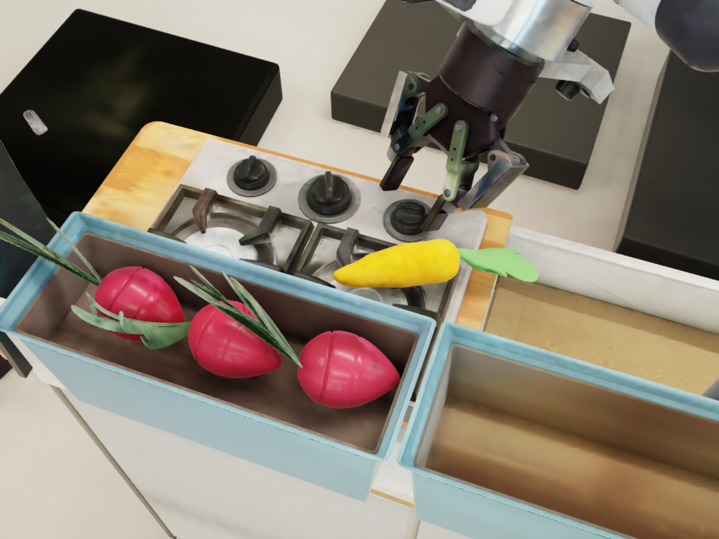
Q1. Across, is the stove knob near (326, 187) bigger than 100 mm? Yes or no?
A1. no

Q2. The toy carrot and the toy radish near (114, 294): which of them is farther from the lens?
A2. toy carrot

